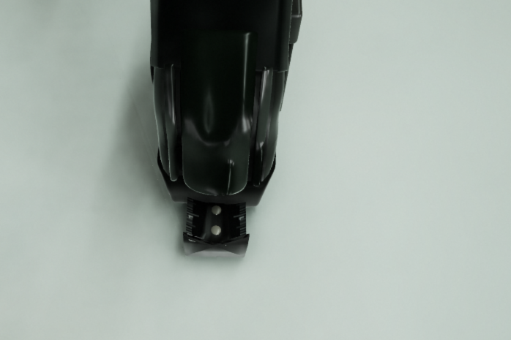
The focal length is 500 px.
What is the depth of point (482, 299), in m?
0.18
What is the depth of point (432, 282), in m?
0.18
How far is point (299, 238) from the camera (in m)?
0.19
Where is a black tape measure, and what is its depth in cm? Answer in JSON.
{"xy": [250, 6], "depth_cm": 14.0}
